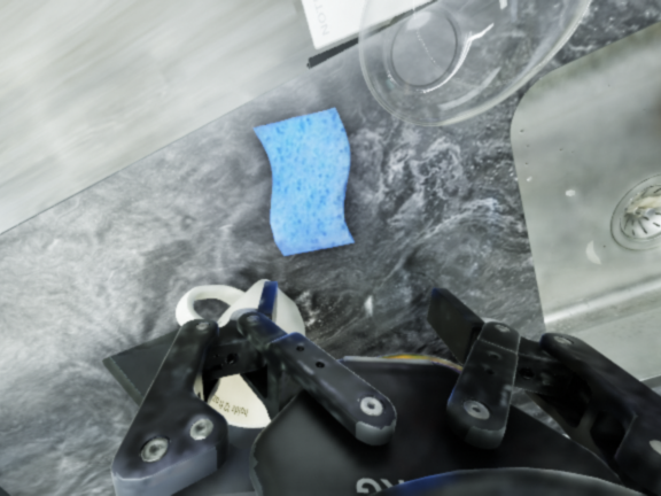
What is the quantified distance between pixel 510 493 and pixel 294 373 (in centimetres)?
5.6

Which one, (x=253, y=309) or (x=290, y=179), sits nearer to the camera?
(x=253, y=309)

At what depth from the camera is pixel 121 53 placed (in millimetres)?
874

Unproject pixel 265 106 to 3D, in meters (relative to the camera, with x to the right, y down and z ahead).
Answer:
(-0.060, -0.126, 0.238)

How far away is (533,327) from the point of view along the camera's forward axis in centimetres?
34.8

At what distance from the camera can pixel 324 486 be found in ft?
0.19

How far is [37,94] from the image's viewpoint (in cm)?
87.5

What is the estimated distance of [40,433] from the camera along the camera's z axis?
0.34 m

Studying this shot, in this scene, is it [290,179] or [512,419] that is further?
[290,179]

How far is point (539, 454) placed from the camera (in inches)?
2.87

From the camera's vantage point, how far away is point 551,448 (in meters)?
0.07

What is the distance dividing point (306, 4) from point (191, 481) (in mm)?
415

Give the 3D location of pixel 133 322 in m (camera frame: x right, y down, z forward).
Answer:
(-0.235, 0.087, 0.295)

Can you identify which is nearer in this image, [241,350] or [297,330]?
[241,350]

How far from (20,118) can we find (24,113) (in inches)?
1.25

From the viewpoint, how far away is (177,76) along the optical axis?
0.92m

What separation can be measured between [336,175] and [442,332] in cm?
14.9
